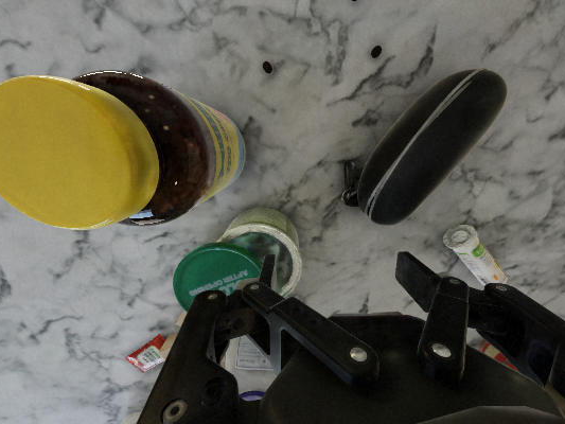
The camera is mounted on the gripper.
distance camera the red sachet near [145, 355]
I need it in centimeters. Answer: 31.3 cm
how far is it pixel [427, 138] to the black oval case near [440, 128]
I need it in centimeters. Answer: 1.1 cm
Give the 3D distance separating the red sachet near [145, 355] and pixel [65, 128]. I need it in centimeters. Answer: 33.7 cm
